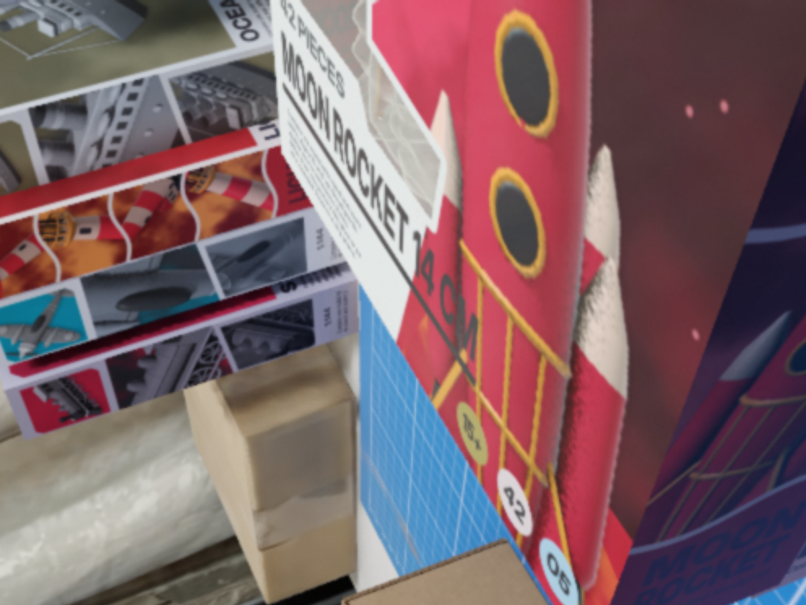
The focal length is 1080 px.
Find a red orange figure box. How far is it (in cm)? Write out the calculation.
Location: (98, 218)
Endpoints: (111, 166), (139, 258)
Size in pixels = sqrt((139 - 111)^2 + (258 - 166)^2) = 96 px
Actual size: about 4.3 cm
Depth = focal length * actual size / size in pixels = 1080 * 4.3 / 96 = 48.4 cm
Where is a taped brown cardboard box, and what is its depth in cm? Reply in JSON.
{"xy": [286, 448], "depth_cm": 62.3}
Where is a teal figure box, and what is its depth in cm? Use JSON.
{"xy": [176, 269], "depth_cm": 49.4}
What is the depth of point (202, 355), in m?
0.535
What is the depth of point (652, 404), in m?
0.139
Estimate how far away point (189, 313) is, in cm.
52.7
